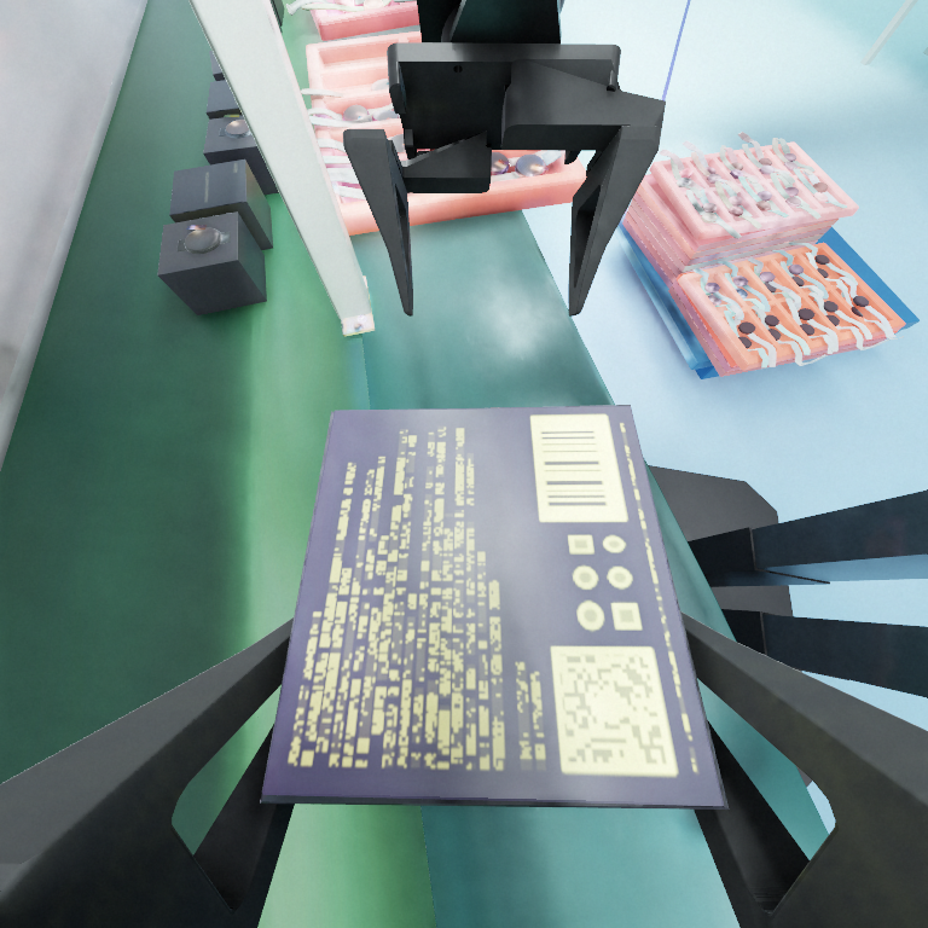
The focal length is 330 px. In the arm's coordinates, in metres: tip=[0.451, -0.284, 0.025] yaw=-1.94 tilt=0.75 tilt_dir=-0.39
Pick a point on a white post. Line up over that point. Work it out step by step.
White post: at (267, 111)
Going straight down, the gripper lands at: (480, 602)
Offset right in the image ≈ -0.142 m
Offset up in the image ≈ 0.329 m
Image right, in the arm's axes = (cos(yaw), sin(yaw)) = (cos(-1.94), sin(-1.94)) = (-0.361, -0.933)
Image up, in the arm's axes = (-sin(yaw), cos(yaw)) = (0.933, -0.361)
Move = offset right * image right + offset up * image up = -0.142 * (-0.361, -0.933) + 0.329 * (0.933, -0.361) = (0.358, 0.014) m
New position = tip + move = (0.451, -0.284) + (0.358, 0.014) = (0.809, -0.270) m
Length of the move = sqrt(0.358^2 + 0.014^2) = 0.358 m
Lined up already (within 0.02 m)? 0.358 >= 0.02, so no
